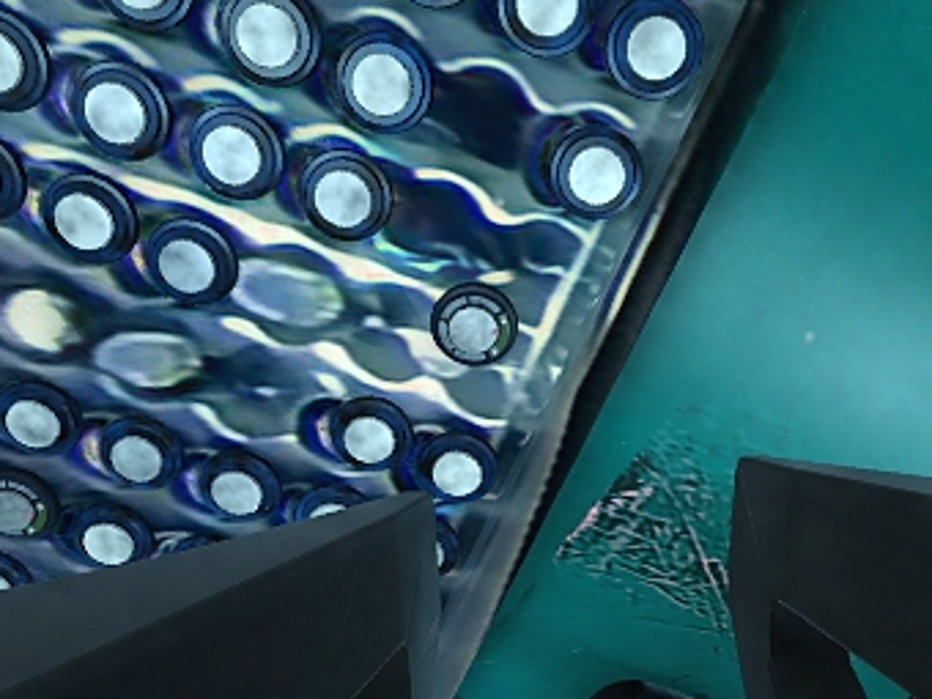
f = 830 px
What move in the plane perpendicular to the gripper's axis makes the tool tip face the small round speaker at pixel (464, 319) head-on?
You'd go 19 mm left and 0 mm up.

Straight-line distance, gripper fingertips to the clear plastic tray at pixel (193, 365)?
I'd put it at 108 mm.

If the gripper moves 40 mm in the direction it points, is it still short of the small round speaker at pixel (464, 319), or not? True or false?
true

